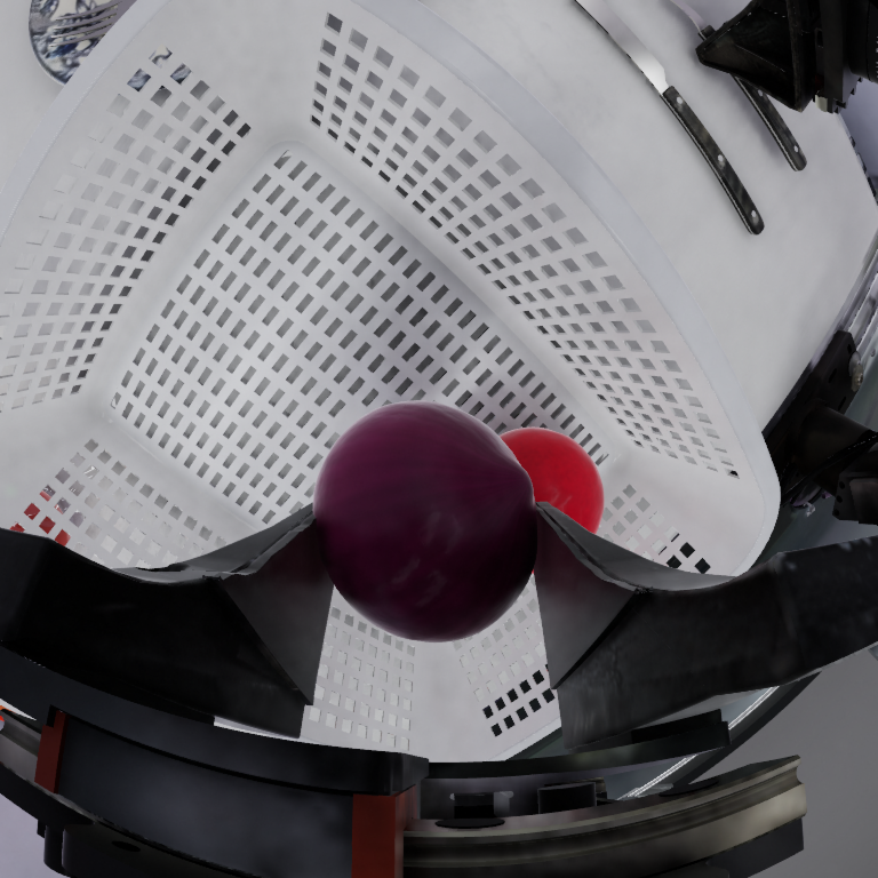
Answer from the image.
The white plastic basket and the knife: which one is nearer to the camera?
The white plastic basket.
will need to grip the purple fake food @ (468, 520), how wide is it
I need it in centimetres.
Roughly 6.2 cm.
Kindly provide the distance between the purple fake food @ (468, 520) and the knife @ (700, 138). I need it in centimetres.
Roughly 26.4 cm.
